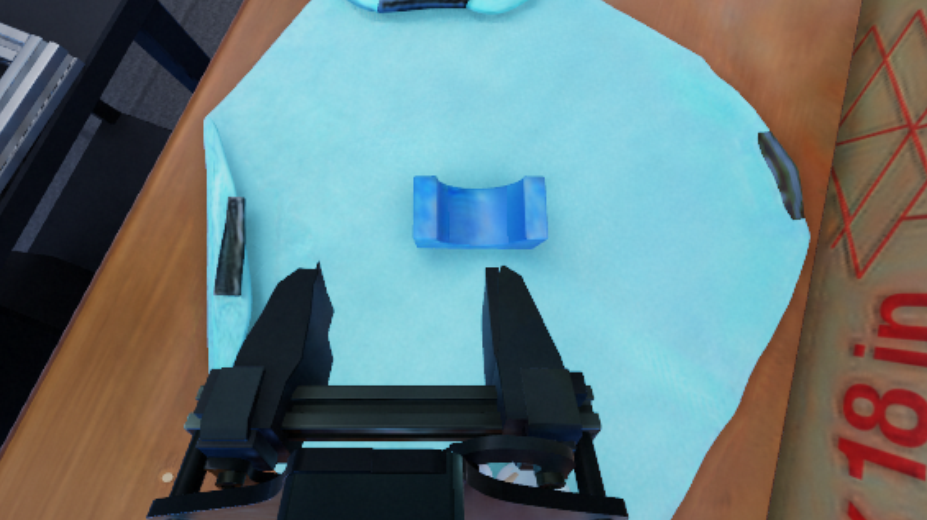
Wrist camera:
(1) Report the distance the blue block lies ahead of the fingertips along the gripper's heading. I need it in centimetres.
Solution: 6.3cm.
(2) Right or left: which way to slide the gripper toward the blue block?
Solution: Right.
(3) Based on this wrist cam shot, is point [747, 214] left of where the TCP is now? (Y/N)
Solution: N.
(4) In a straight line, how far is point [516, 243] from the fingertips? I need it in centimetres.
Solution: 7.5cm.
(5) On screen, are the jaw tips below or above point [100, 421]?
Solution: Above.
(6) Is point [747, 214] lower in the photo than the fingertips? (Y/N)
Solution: N.
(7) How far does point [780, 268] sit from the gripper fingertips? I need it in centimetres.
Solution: 19.5cm.
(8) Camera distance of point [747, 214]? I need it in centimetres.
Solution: 21.6cm.
